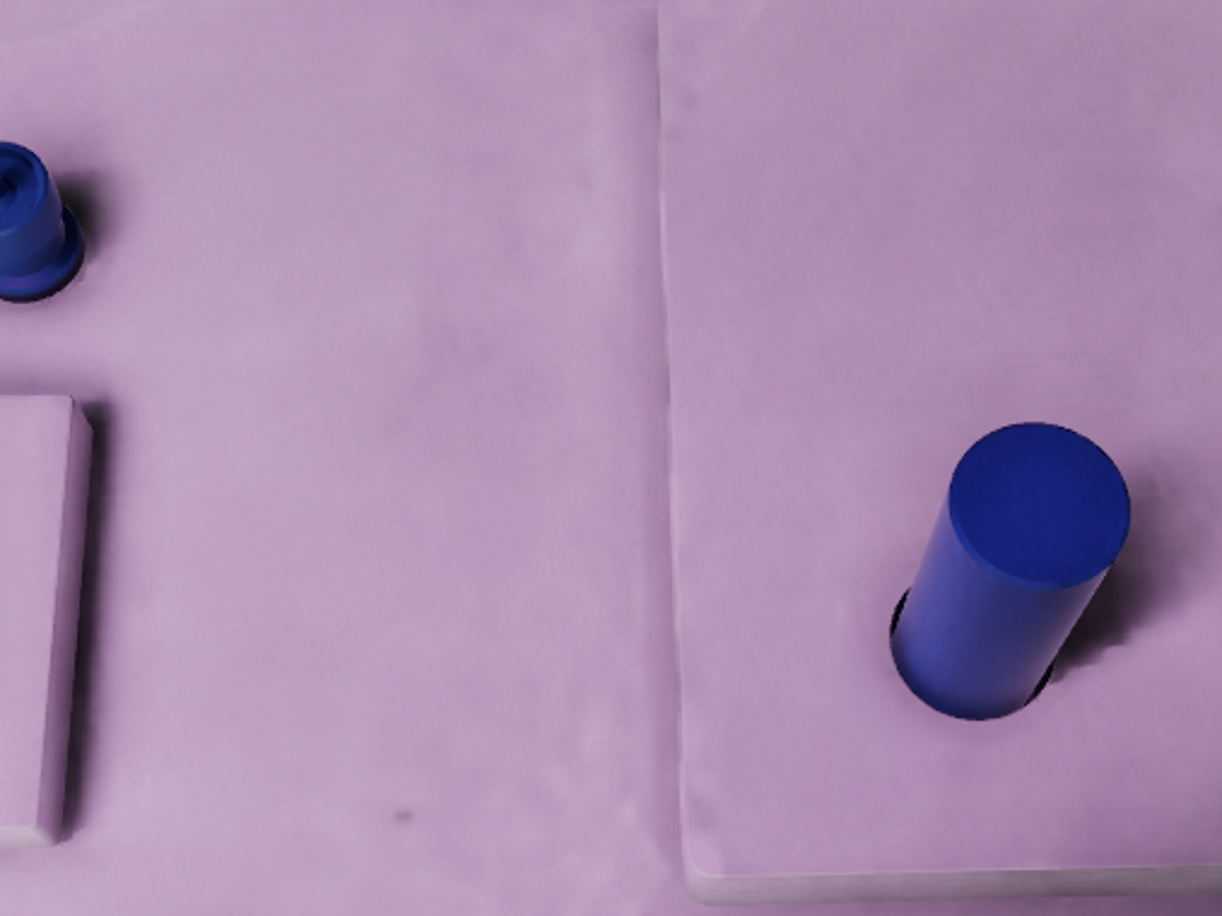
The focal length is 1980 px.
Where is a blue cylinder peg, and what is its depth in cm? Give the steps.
Location: (1025, 586)
Opposite edges: (930, 532), (1084, 609)
Size in pixels = sqrt((1084 - 930)^2 + (609 - 532)^2) = 172 px
True size ≈ 1.5 cm
Depth = focal length * true size / size in pixels = 1980 * 1.5 / 172 = 17.3 cm
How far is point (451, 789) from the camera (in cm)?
21.1
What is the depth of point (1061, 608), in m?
0.17
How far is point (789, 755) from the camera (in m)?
0.20
